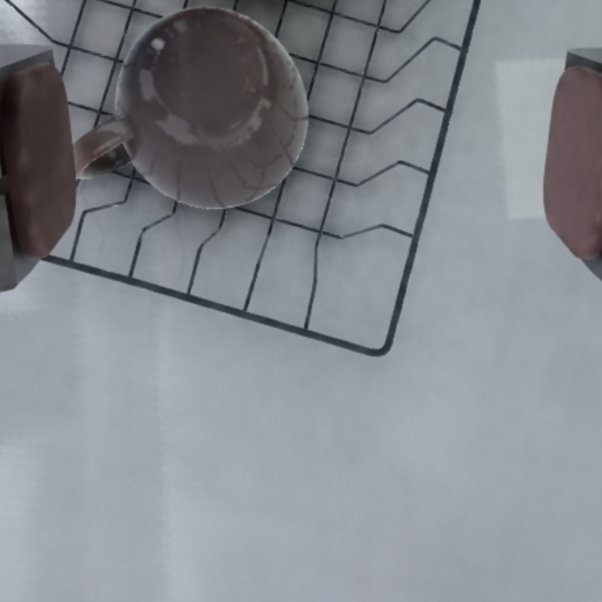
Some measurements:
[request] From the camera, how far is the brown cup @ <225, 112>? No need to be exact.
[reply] 0.35 metres
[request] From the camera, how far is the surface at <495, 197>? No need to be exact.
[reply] 0.43 metres
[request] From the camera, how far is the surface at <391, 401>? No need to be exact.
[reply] 0.43 metres
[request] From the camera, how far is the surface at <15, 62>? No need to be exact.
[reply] 0.12 metres
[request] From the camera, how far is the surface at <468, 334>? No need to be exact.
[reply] 0.43 metres
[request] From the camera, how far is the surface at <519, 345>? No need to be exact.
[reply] 0.43 metres
